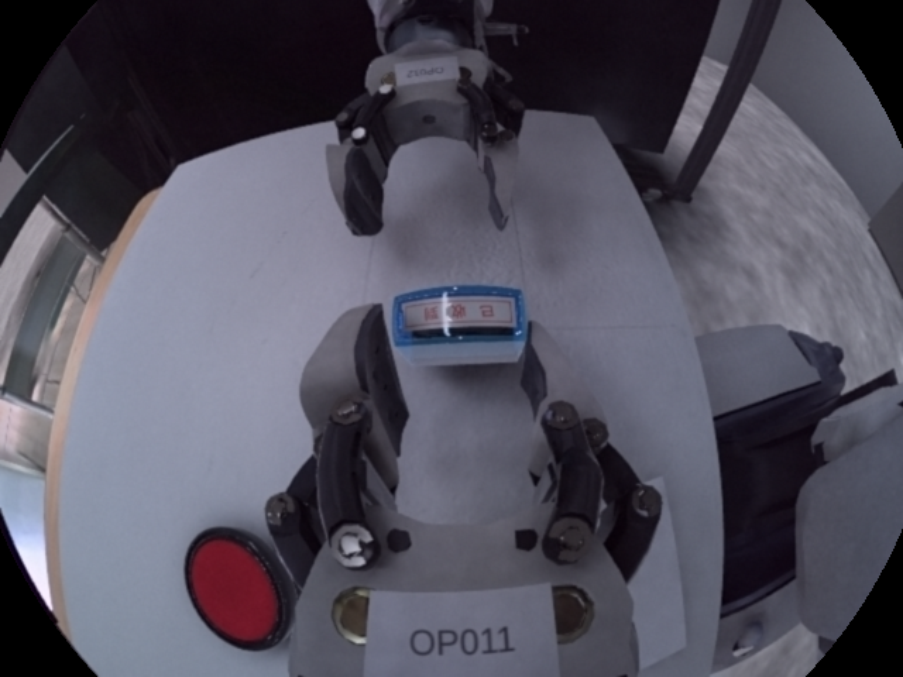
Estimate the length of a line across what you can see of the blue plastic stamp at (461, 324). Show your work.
Actual span ≈ 4.5 cm
Edges: (391, 327), (526, 322)
Span in the image = √((526 - 391)² + (327 - 322)²) = 135 px
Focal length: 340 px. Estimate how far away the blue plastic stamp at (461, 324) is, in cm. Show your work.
Distance = focal length · actual span / span in the image = 340 · 4.5 / 135 = 11.3 cm
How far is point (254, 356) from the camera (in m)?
0.17
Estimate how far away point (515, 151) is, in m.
0.15
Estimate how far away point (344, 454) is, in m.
0.07
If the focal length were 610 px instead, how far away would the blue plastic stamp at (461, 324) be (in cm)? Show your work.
Distance = focal length · actual span / span in the image = 610 · 4.5 / 135 = 20.3 cm
